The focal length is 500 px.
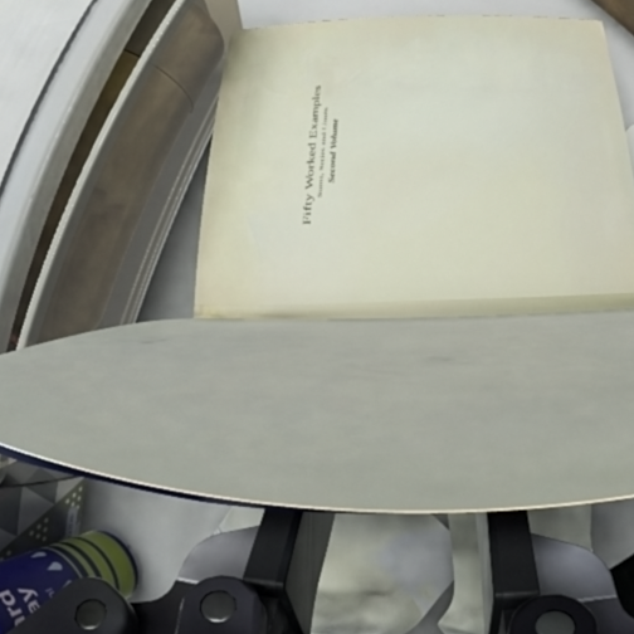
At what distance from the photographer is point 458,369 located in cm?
12.2

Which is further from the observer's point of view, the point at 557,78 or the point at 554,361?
the point at 557,78

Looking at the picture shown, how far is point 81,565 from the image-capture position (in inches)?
10.13

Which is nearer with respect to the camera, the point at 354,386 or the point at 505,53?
the point at 354,386

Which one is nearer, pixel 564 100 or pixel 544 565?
pixel 544 565

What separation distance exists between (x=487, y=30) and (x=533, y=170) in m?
0.10

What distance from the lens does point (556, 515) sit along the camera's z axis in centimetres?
24.6

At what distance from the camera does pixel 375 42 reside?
0.26 metres

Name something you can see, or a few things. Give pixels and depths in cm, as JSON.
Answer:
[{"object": "white container lid", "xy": [73, 83], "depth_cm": 20.2}, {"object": "book", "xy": [422, 190], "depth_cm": 24.6}]

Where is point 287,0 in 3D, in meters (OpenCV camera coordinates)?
(-0.035, -0.239, 0.333)

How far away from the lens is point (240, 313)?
26.1 cm

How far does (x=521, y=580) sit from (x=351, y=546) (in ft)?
0.74

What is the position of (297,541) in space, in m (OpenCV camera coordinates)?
(-0.005, 0.036, 0.076)

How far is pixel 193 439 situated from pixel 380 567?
0.22 metres

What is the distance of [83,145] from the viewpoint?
0.25 meters

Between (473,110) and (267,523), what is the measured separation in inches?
9.45

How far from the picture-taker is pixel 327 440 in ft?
0.28

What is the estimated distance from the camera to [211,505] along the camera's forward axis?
11.67 inches
